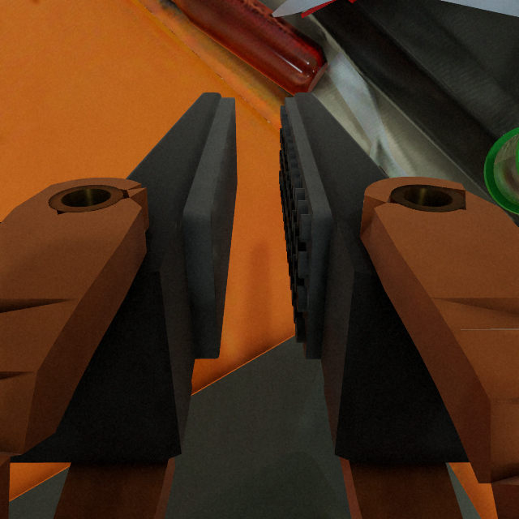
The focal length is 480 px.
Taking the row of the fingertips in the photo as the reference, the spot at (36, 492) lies below it.
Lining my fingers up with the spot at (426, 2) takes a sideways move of 65 mm right.
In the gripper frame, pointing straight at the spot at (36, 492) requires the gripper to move down.
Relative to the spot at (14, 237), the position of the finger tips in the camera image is higher.
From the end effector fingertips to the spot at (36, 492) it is 171 mm.
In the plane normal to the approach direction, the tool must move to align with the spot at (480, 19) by 86 mm right and 20 mm up.
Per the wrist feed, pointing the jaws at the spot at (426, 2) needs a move up.
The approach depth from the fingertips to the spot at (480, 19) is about 102 mm.
